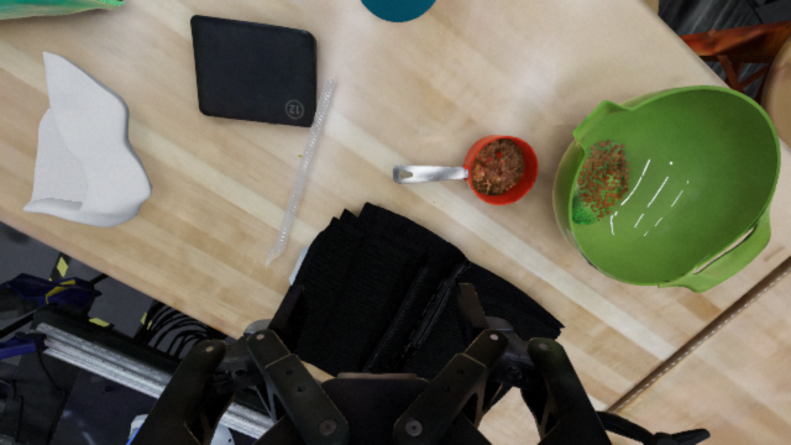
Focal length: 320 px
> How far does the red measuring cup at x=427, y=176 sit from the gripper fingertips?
About 176 mm
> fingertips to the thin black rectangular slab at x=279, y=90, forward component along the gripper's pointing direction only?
About 189 mm
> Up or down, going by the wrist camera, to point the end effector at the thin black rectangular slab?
Up
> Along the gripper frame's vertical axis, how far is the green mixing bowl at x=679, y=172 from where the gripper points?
27 mm up
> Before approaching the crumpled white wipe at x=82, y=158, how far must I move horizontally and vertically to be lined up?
307 mm left; 48 mm up
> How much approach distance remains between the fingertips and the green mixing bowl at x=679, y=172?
About 184 mm
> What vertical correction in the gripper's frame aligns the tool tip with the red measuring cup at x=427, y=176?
27 mm up
